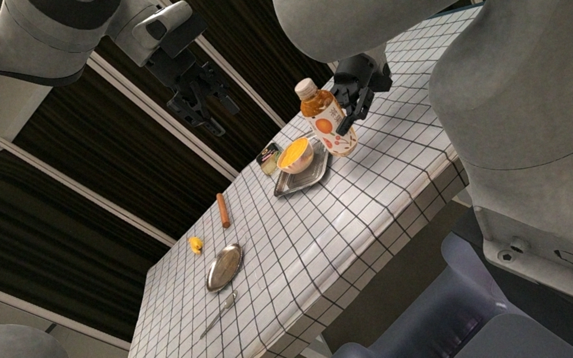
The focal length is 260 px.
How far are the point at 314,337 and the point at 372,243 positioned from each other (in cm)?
20.9

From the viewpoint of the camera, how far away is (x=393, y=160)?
54.3cm

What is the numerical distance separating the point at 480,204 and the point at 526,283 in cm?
17.8

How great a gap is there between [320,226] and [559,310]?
364 millimetres

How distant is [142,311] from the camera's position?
910 mm

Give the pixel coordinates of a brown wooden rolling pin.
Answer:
(226,222)

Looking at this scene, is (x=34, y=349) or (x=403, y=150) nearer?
(x=34, y=349)

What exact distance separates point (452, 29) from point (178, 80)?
710 millimetres

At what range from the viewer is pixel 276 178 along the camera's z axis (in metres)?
0.85

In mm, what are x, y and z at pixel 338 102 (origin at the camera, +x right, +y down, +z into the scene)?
(110, -161, 558)

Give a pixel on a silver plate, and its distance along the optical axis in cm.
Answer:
(214, 279), 72.3 cm

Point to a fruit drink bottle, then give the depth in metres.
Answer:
(323, 113), 0.516 metres

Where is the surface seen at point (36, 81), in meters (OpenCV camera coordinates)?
(-0.363, -0.141, 0.383)

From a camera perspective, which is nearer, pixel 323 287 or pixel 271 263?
pixel 323 287

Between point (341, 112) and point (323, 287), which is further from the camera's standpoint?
point (341, 112)

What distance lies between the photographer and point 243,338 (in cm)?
51.5

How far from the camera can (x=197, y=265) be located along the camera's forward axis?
0.84 m

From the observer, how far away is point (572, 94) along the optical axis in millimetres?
177

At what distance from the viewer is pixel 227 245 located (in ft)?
2.60

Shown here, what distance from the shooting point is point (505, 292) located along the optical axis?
1.571 ft
